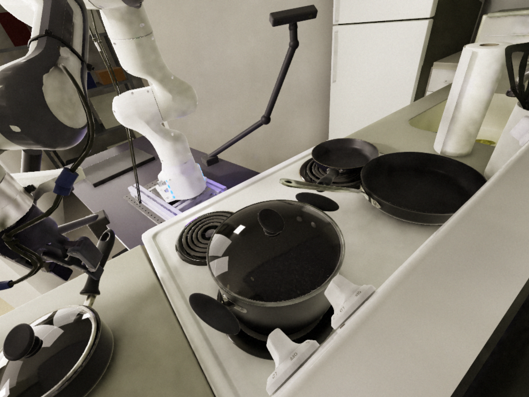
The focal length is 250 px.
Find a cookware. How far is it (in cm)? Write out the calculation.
Pixel: (267, 233)
Endpoints: (206, 252), (345, 252)
Apparent size = 345 - 206 = 139 px
True size ≈ 22.5 cm
Depth = focal length · true size / apparent size = 250 · 22.5 / 139 = 40.5 cm
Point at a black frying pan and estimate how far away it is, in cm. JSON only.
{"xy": [444, 183], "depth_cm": 65.5}
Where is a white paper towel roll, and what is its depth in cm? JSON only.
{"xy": [484, 64], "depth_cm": 62.1}
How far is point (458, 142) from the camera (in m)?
0.743
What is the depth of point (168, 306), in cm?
49.0
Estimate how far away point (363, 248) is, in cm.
54.5
